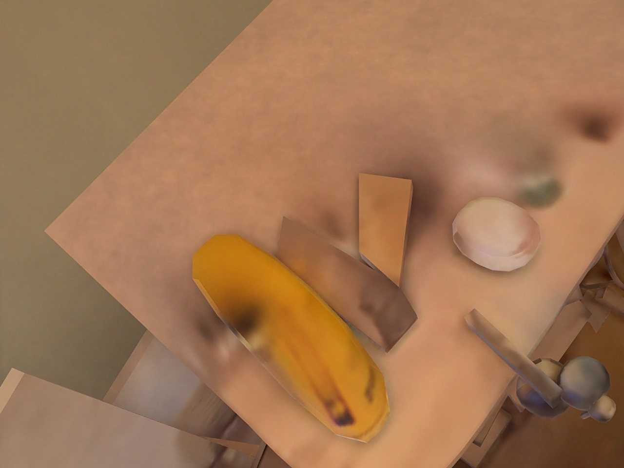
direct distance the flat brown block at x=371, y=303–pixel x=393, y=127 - 25.0 centimetres
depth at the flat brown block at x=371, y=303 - 59.3 centimetres
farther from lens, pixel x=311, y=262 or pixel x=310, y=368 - pixel x=311, y=262
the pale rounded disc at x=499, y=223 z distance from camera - 56.6 centimetres
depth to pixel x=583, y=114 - 66.3 centimetres
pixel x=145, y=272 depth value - 72.3 centimetres
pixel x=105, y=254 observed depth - 75.6 centimetres
